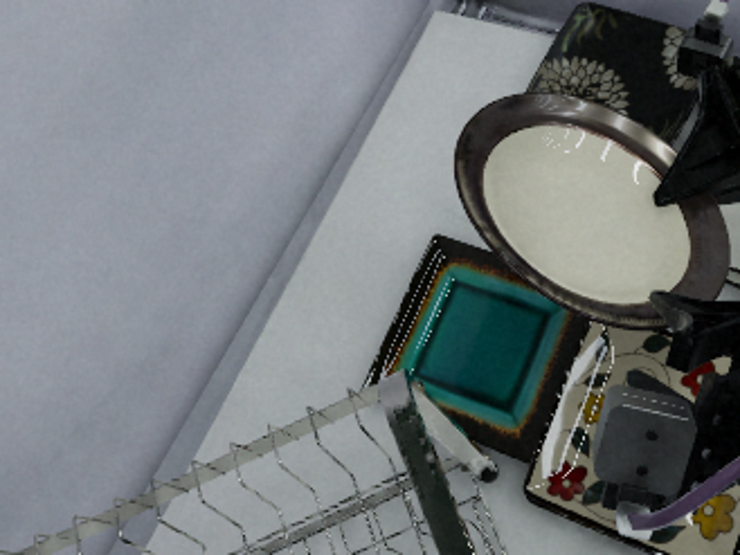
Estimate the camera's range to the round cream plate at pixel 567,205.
The round cream plate at pixel 567,205 has a depth from the camera of 65.6 cm.
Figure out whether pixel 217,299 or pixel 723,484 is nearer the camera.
Measured from the camera, the closer of pixel 723,484 and pixel 217,299 is pixel 723,484.
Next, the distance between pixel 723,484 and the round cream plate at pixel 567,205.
The real-world distance between pixel 723,484 and the round cream plate at pixel 567,205 is approximately 34.7 cm.
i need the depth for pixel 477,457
Measured from the camera, pixel 477,457 is 84.2 cm away.
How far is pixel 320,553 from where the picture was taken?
In camera coordinates, pixel 320,553 has a depth of 96.0 cm.
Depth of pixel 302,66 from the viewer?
The photo places pixel 302,66 at a depth of 100.5 cm.
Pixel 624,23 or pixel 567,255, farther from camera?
Of pixel 624,23 and pixel 567,255, the more remote from the camera is pixel 624,23.
